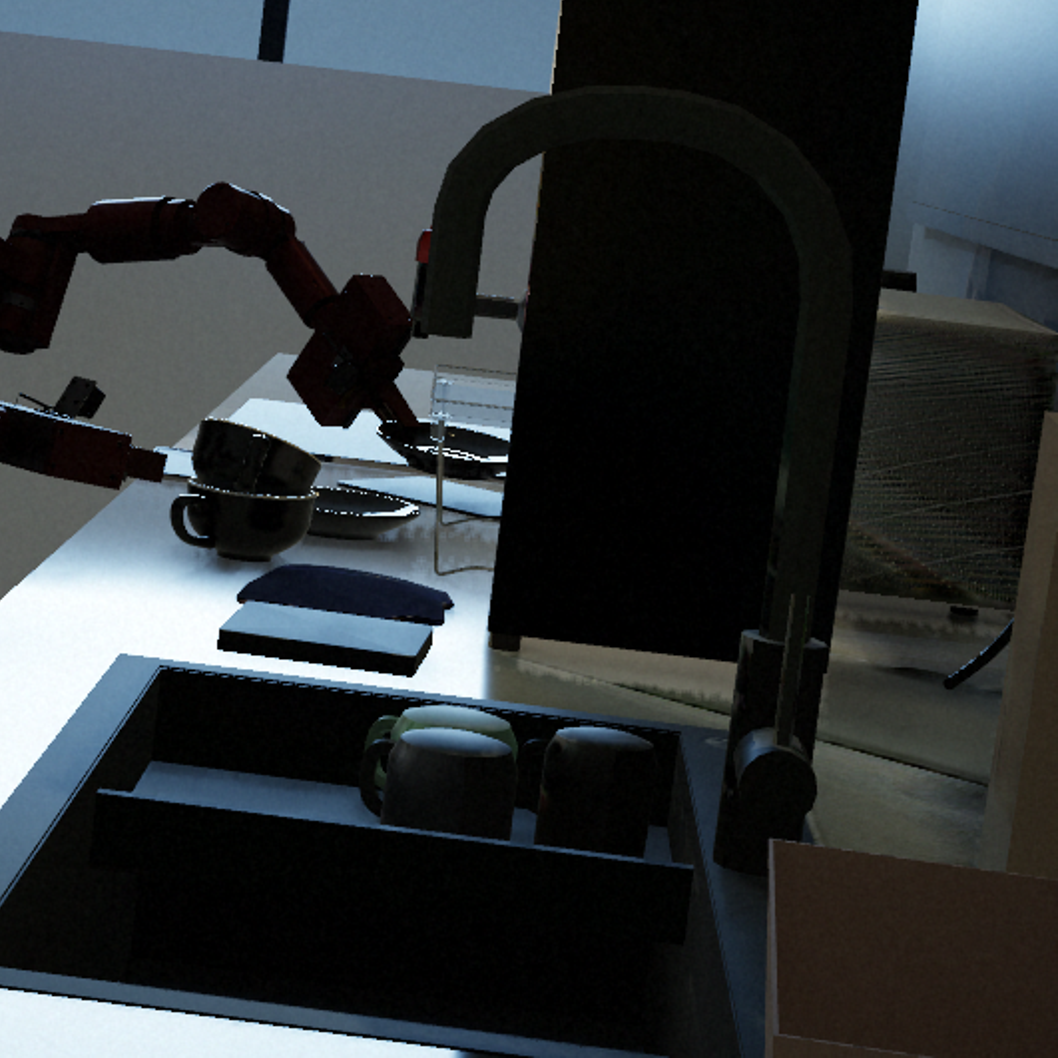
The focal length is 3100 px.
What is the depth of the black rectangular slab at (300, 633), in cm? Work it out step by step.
Real span ≈ 14.4 cm
Endpoints: (223, 623), (427, 652)
Apparent span = √((427 − 223)² + (652 − 623)²) = 206 px
Distance from the camera = focal length × real span / apparent span = 3100 × 14.4 / 206 = 216.7 cm
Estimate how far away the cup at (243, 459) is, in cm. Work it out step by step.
Real span ≈ 10.2 cm
Endpoints: (193, 447), (315, 478)
Apparent span = √((315 − 193)² + (478 − 447)²) = 126 px
Distance from the camera = focal length × real span / apparent span = 3100 × 10.2 / 126 = 251.0 cm
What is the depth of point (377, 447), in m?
3.323
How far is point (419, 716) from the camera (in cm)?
194.9
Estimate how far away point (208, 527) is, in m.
2.498
